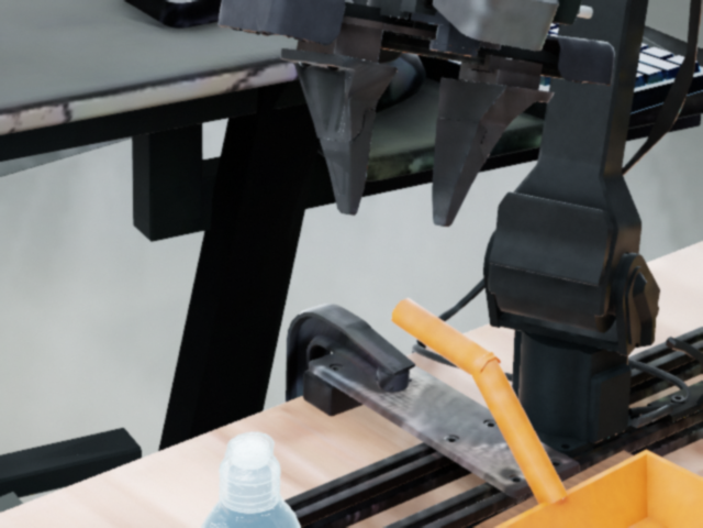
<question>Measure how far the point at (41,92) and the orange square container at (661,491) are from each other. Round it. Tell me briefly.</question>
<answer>Just about 0.6 m.</answer>
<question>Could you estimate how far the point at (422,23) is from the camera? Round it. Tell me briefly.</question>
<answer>Estimated at 1.2 m.</answer>
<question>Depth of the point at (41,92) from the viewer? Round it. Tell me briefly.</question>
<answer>Close to 1.7 m.</answer>
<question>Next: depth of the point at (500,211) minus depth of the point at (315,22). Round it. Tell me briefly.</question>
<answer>About 0.3 m further away.</answer>
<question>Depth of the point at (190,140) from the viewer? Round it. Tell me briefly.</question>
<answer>Roughly 1.8 m from the viewpoint.</answer>
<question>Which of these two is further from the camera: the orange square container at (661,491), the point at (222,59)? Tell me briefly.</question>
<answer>The point at (222,59).</answer>
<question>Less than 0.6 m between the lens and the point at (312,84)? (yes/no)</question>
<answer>no</answer>
